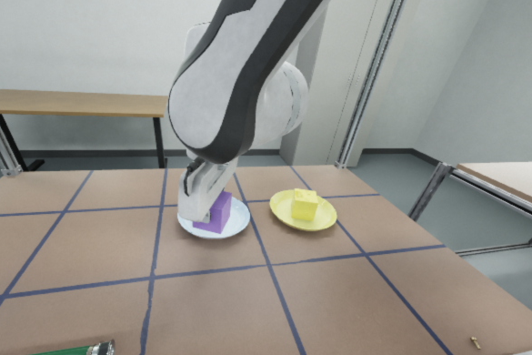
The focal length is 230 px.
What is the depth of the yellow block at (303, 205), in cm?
64.2
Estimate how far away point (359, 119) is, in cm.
83.1
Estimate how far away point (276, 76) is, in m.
0.234
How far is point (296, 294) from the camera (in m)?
0.439
